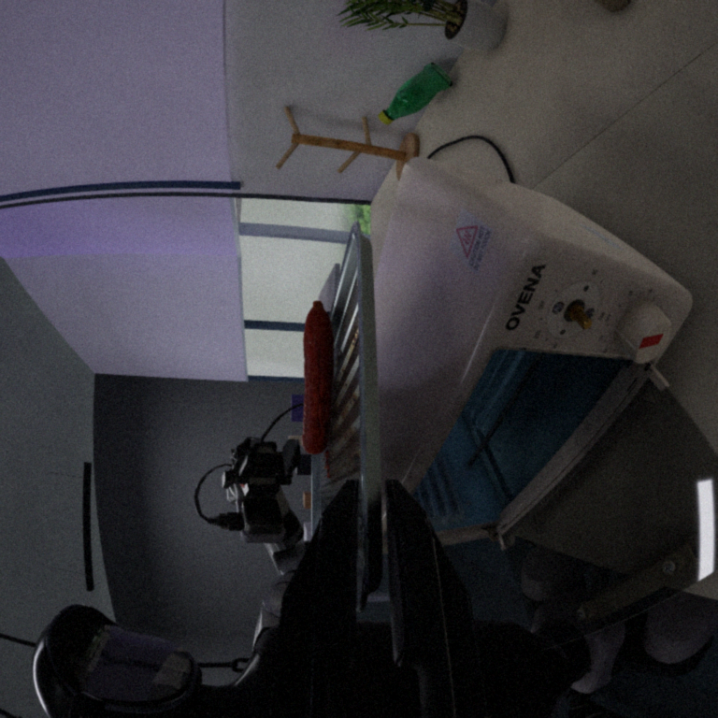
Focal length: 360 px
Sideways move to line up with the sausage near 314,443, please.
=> Left by 1.2 in.
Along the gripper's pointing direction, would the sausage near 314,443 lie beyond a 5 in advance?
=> No.
